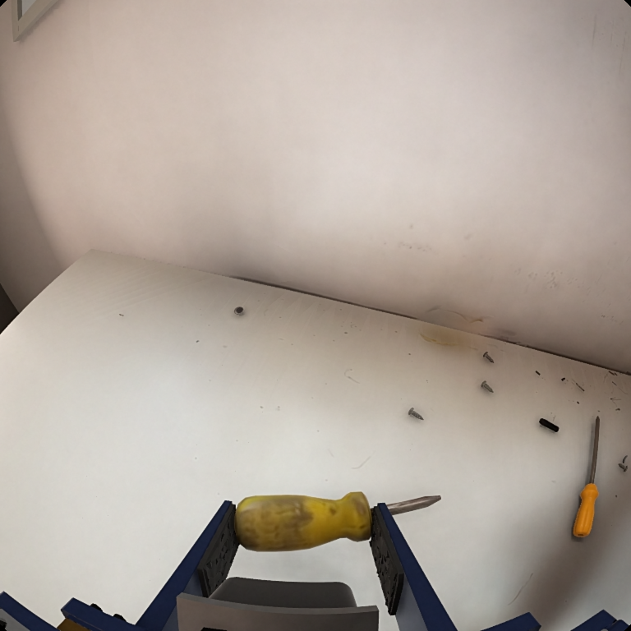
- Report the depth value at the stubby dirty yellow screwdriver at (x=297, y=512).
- about 4.5 inches
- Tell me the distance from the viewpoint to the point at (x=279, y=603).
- about 1.2 inches
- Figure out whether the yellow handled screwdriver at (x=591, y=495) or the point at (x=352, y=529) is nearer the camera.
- the point at (x=352, y=529)
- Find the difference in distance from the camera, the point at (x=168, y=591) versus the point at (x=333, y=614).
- about 1.2 inches
